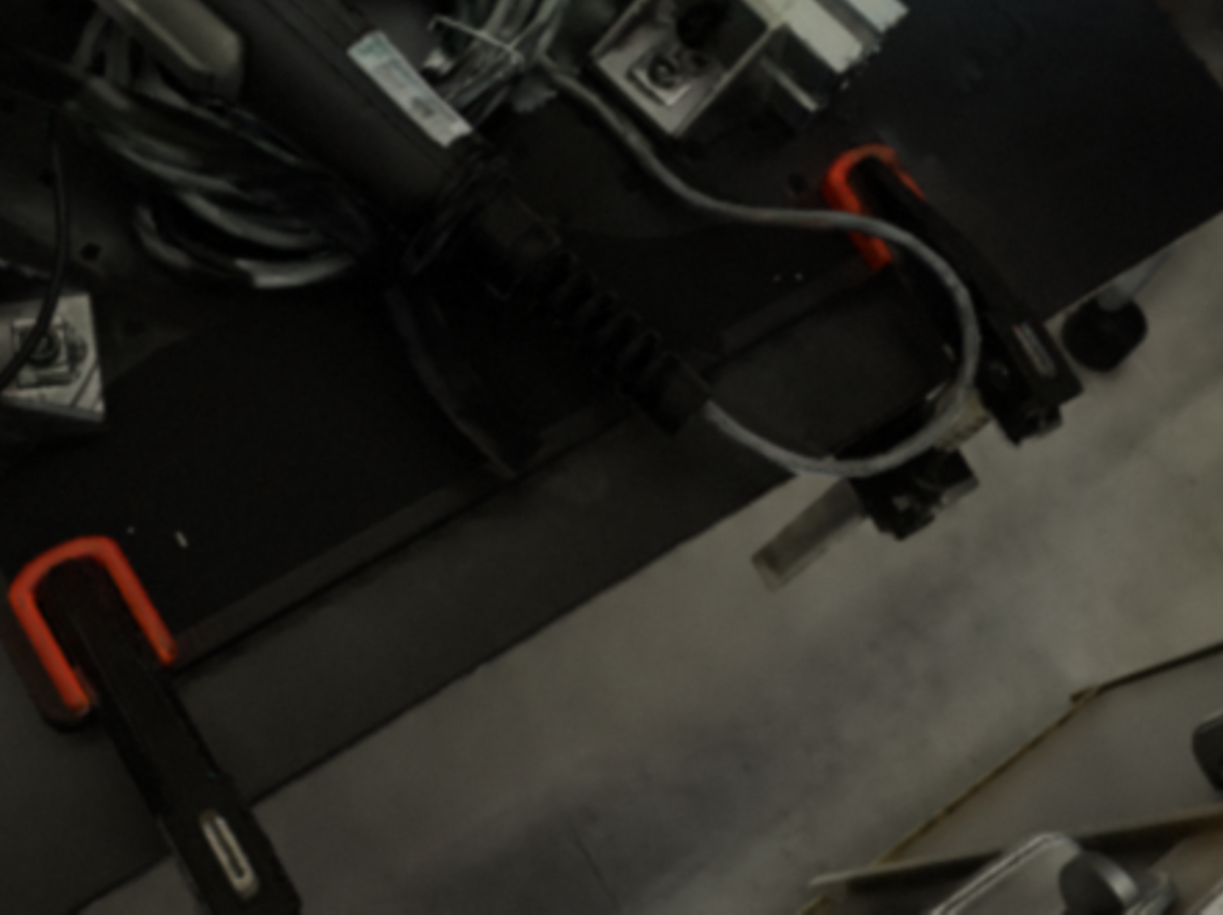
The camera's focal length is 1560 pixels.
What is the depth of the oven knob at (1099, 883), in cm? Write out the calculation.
Physical size ~ 4.1 cm
Endpoints: (1059, 883), (1158, 883)
Apparent size = 1158 - 1059 = 99 px
Depth = focal length * physical size / apparent size = 1560 * 4.1 / 99 = 64.6 cm
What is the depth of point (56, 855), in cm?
37.5
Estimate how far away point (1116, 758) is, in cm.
96.5
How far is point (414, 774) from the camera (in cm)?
107.8
